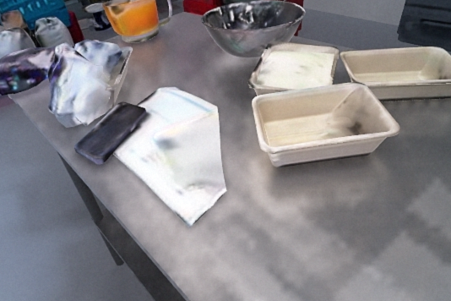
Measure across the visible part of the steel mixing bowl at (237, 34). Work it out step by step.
Physical size: about 19.3 cm
Opposite edges: (206, 29), (297, 29)
Size in pixels = 297 - 206 = 91 px
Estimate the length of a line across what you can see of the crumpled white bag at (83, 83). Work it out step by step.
Physical size: about 10.4 cm
Opposite edges: (48, 76), (105, 88)
Size in pixels = sqrt((105 - 48)^2 + (88 - 76)^2) = 58 px
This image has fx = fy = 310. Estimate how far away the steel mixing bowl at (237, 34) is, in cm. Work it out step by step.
Distance = focal length * physical size / size in pixels = 310 * 19.3 / 91 = 65.7 cm
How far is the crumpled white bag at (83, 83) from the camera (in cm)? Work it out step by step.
Distance = focal length * physical size / size in pixels = 310 * 10.4 / 58 = 55.6 cm
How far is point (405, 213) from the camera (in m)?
0.352
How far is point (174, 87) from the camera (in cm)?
64.8
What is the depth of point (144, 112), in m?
0.566
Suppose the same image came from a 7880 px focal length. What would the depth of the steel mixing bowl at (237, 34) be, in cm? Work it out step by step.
Distance = focal length * physical size / size in pixels = 7880 * 19.3 / 91 = 1671.3 cm
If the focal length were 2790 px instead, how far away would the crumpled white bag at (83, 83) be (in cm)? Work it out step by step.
Distance = focal length * physical size / size in pixels = 2790 * 10.4 / 58 = 500.3 cm
